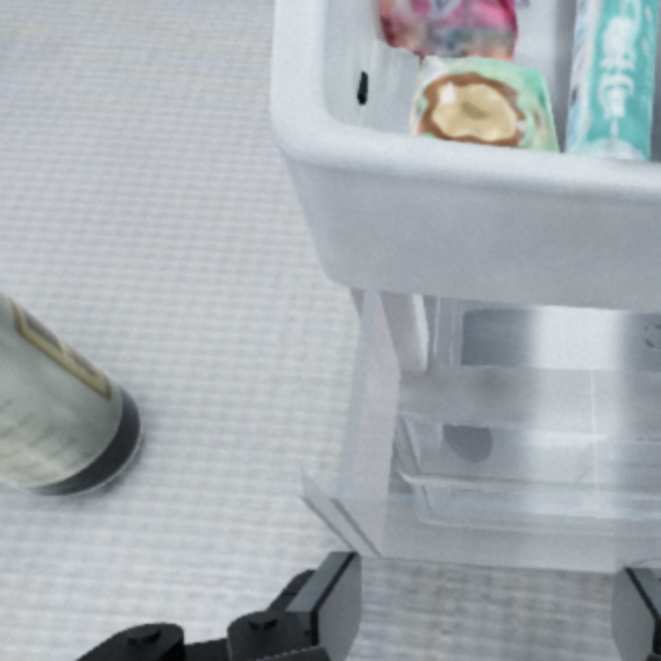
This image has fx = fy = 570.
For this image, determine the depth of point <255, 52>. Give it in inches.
Looks like 19.9 inches.
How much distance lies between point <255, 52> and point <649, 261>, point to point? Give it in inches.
I get 17.8 inches.
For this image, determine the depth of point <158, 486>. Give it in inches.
12.7 inches.
